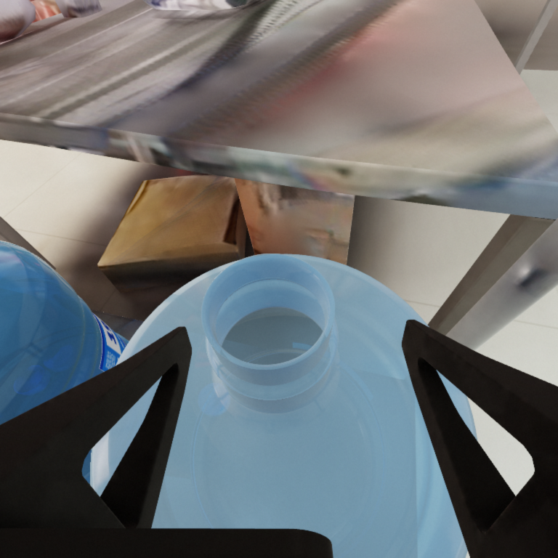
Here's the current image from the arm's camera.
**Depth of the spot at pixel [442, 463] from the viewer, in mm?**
92 mm

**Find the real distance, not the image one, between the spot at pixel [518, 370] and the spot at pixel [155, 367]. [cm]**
10.1 cm

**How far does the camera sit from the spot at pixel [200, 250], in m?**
0.757 m

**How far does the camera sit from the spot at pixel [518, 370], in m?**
0.071 m

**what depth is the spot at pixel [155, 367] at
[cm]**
9.2 cm

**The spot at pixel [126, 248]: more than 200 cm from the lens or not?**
no

